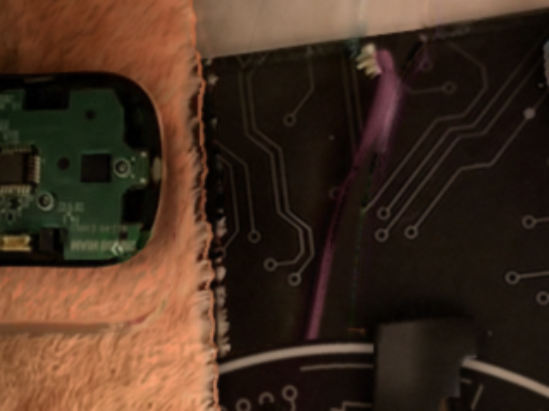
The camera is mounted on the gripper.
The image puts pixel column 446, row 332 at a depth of 11 cm.
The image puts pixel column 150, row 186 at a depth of 14 cm.
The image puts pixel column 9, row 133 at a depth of 15 cm.
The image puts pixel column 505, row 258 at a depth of 11 cm.
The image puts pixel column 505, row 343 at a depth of 11 cm.
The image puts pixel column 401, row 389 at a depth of 11 cm.
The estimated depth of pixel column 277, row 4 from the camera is 14 cm.
